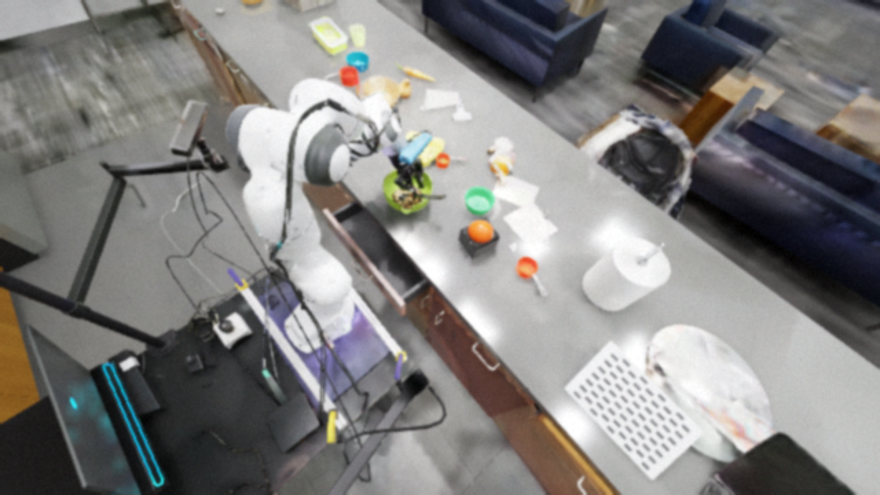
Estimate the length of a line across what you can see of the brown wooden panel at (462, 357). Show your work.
True size: about 51.0 cm
Edge pixels: (429, 319), (510, 411)
Apparent size = sqrt((510 - 429)^2 + (411 - 319)^2) = 123 px
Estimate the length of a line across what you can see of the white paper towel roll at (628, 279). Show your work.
True size: about 16.6 cm
Edge pixels: (609, 250), (640, 297)
Apparent size = sqrt((640 - 609)^2 + (297 - 250)^2) = 56 px
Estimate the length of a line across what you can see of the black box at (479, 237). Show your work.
True size: about 12.7 cm
Edge pixels: (464, 247), (494, 228)
Apparent size = sqrt((494 - 464)^2 + (247 - 228)^2) = 36 px
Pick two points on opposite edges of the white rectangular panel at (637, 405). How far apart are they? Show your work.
True size: about 19.5 cm
Edge pixels: (609, 434), (657, 386)
Apparent size = sqrt((657 - 609)^2 + (434 - 386)^2) = 68 px
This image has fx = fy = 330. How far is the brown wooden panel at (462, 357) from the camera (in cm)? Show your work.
Distance = focal length * true size / apparent size = 330 * 51.0 / 123 = 136.8 cm
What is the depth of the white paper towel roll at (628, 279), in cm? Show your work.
Distance = focal length * true size / apparent size = 330 * 16.6 / 56 = 97.8 cm
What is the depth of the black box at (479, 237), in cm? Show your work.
Distance = focal length * true size / apparent size = 330 * 12.7 / 36 = 116.4 cm
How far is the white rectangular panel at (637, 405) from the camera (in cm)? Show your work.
Distance = focal length * true size / apparent size = 330 * 19.5 / 68 = 94.6 cm
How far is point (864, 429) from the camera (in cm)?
99.7
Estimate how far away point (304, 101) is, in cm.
59.4
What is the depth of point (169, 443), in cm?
91.5
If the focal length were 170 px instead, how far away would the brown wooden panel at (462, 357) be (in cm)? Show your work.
Distance = focal length * true size / apparent size = 170 * 51.0 / 123 = 70.5 cm
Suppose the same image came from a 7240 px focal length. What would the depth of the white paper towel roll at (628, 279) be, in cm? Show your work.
Distance = focal length * true size / apparent size = 7240 * 16.6 / 56 = 2146.1 cm
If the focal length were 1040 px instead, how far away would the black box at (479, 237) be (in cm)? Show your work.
Distance = focal length * true size / apparent size = 1040 * 12.7 / 36 = 366.9 cm
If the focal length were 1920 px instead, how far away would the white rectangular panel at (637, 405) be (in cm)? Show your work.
Distance = focal length * true size / apparent size = 1920 * 19.5 / 68 = 550.6 cm
